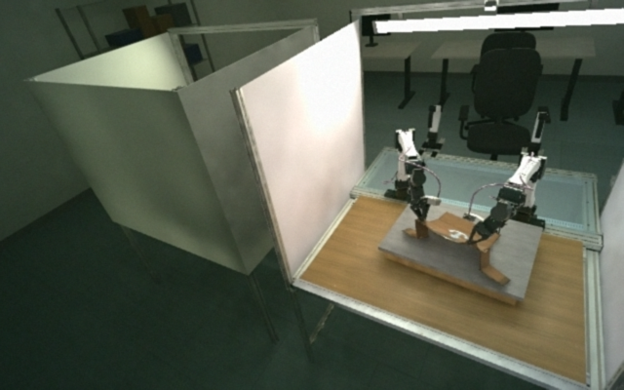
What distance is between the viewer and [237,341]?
2273 mm

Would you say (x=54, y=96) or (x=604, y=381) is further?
(x=54, y=96)

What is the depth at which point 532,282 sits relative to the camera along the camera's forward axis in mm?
1437

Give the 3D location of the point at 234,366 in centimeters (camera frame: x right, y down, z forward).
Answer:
(-48.3, 106.6, 214.0)

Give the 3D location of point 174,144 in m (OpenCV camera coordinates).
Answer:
(-0.578, -0.210, 1.437)

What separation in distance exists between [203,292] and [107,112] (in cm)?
157.8

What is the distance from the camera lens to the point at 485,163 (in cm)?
218.1

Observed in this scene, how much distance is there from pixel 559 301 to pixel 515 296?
0.201 meters

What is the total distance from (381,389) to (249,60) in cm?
183.4

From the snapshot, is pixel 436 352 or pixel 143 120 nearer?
pixel 143 120

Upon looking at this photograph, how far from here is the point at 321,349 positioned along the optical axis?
2142 mm

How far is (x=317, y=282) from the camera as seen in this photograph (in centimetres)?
160.7

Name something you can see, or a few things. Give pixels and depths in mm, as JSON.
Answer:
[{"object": "brown shirt", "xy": [446, 229], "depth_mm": 1596}]

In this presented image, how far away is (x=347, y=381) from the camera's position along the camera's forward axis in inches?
77.26

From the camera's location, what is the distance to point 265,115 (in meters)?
1.292

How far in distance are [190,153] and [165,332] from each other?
5.275 ft

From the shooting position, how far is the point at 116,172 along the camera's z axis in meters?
1.891

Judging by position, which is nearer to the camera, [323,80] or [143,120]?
[143,120]
